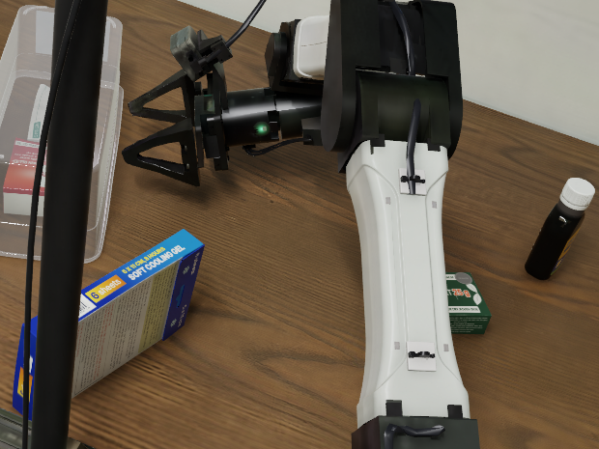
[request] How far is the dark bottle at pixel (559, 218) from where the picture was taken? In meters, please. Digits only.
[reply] 0.981
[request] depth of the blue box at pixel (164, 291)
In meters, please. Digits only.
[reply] 0.798
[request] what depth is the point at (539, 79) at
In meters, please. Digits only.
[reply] 1.247
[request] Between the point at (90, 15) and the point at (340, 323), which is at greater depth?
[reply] point at (340, 323)
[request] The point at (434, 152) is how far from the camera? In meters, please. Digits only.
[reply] 0.679
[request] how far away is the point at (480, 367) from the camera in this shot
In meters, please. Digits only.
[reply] 0.906
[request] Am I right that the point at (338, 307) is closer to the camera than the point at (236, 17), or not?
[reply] Yes.
